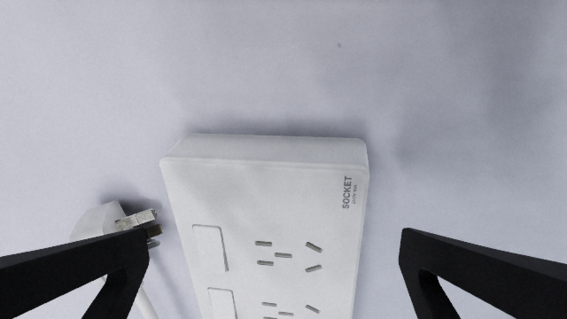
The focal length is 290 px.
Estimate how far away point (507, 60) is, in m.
0.106
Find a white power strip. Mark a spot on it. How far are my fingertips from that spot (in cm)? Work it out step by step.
Where the fingertips would meet: at (273, 244), depth ≈ 10.3 cm
White power strip: at (283, 259), depth ≈ 13.7 cm
Forward = object depth − fingertip depth = 13.7 − 10.3 = 3.4 cm
Right of the fingertips ≈ 0.3 cm
Down from the fingertips ≈ 1.7 cm
Distance = √(forward² + right² + down²) = √(3.4² + 0.3² + 1.7²) = 3.8 cm
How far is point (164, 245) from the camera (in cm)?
18.4
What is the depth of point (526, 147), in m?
0.120
